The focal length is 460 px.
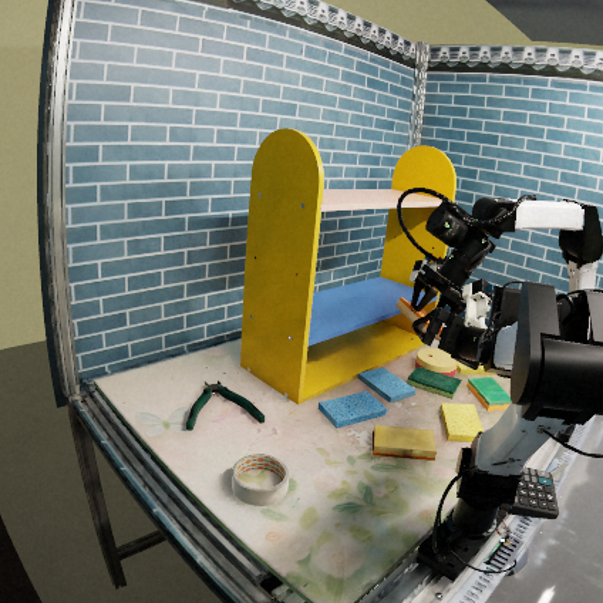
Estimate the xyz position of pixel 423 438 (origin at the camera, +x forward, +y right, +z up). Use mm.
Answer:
(812, 224, -257)

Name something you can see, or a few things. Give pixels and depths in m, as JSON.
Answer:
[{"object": "blue cleaning sponge", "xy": [400, 390], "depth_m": 0.990}, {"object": "bright green cleaning sponge", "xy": [495, 397], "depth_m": 0.956}, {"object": "yellow cleaning sponge", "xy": [455, 421], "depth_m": 0.876}, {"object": "dark green side cutters", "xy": [228, 396], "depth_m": 0.917}, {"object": "beige cleaning sponge", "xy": [415, 438], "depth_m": 0.811}]

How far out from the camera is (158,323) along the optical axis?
105.5 centimetres

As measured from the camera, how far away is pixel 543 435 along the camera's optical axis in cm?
41.4

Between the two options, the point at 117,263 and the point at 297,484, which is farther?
the point at 117,263

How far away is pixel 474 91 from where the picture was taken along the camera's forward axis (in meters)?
1.330

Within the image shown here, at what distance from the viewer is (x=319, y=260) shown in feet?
4.534

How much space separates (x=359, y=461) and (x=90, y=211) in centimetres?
70.3

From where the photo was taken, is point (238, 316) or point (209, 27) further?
point (238, 316)

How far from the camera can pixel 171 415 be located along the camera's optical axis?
84.9 centimetres

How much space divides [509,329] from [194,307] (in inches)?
30.60

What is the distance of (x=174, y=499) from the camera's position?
68.3 cm

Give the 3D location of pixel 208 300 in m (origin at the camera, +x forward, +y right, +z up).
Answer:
(1.139, -0.233, 0.000)

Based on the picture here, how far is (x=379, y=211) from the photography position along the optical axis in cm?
152.4

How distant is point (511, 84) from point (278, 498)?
1.328 metres

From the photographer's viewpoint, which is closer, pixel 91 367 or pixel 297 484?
pixel 297 484

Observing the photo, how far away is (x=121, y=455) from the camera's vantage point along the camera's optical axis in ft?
2.563

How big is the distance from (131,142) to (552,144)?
45.96 inches
